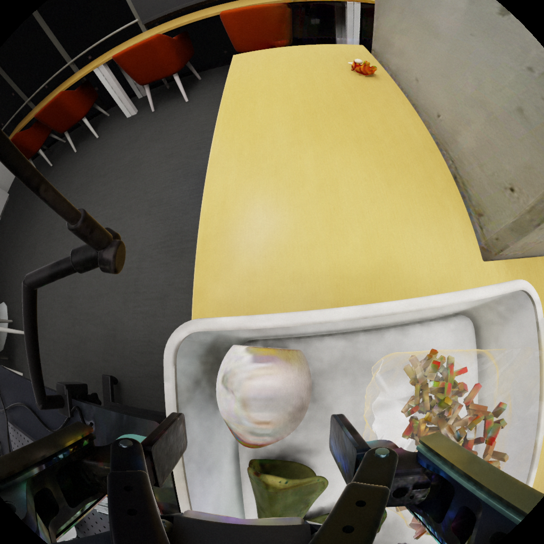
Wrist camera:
Q: Say which is more distant from the camera: the whitish rounded toy located at (246, 399) or the point at (247, 298). Tell me briefly.
A: The more distant is the point at (247, 298).
Q: Work out which of the point at (123, 270) and the point at (388, 82) is closer to the camera. Tell me briefly.
A: Closer: the point at (388, 82)
Q: How far away from the viewer does the point at (244, 427) sit? Report lengths in inches. Tell me briefly.
A: 4.5 inches or so.
Q: Which of the point at (289, 374) and the point at (441, 291) is at the greater distance from the camera? Tell me briefly.
A: That would be the point at (441, 291).
Q: How much distance separates the camera from the point at (430, 134)? Report lengths in inches. Tell me briefly.
A: That's 14.5 inches.
